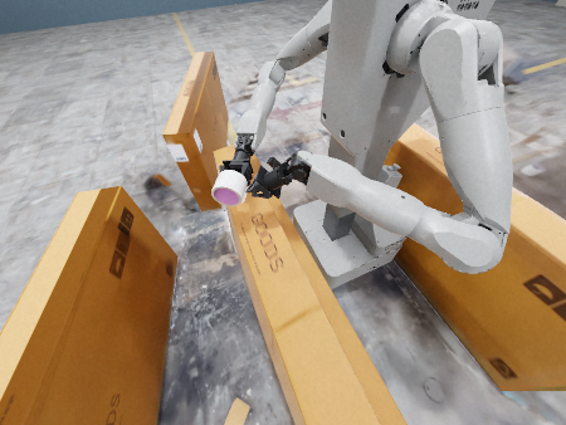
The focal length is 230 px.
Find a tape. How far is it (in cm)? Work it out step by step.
Position in the image: (229, 180)
Edges: (217, 177), (245, 185)
Size in the image = sqrt((245 - 217)^2 + (185 - 177)^2) = 29 px
Actual size: about 9.2 cm
Distance from the camera = focal length * actual size / size in the image = 230 * 9.2 / 29 = 73.0 cm
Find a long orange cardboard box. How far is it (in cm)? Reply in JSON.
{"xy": [303, 327], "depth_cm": 60.1}
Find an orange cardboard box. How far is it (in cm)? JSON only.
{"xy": [198, 143], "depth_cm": 141.0}
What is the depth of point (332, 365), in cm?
53.4
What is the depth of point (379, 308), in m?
1.309
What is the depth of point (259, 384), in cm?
110.8
